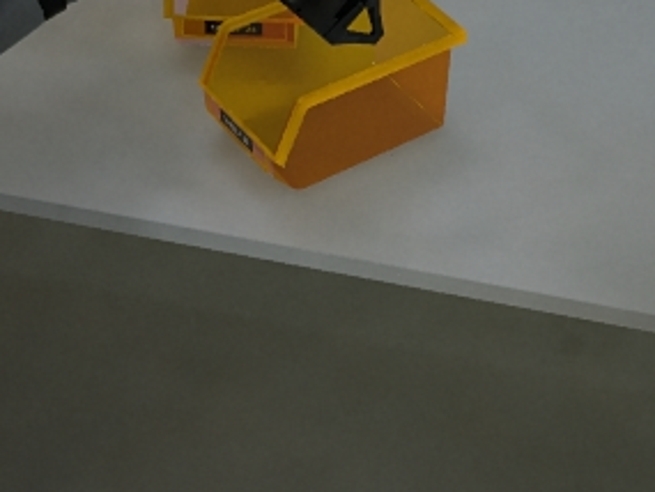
Give me the depth of the surface at (60, 123). A rough figure will do.
=> Looks like 1.6 m.
Find the distance between the surface at (578, 366) and the surface at (483, 152). A rough figure will do.
=> It's about 0.9 m.
Does the surface at (127, 364) sit beyond the 5 m mark from the camera? (yes/no)
=> No
Tell me the distance between the surface at (164, 205) and the surface at (132, 318). A rough figure will do.
=> Best guess: 0.9 m.
What is the depth value of the surface at (132, 318)? A rough figure will do.
=> Looks like 2.5 m.
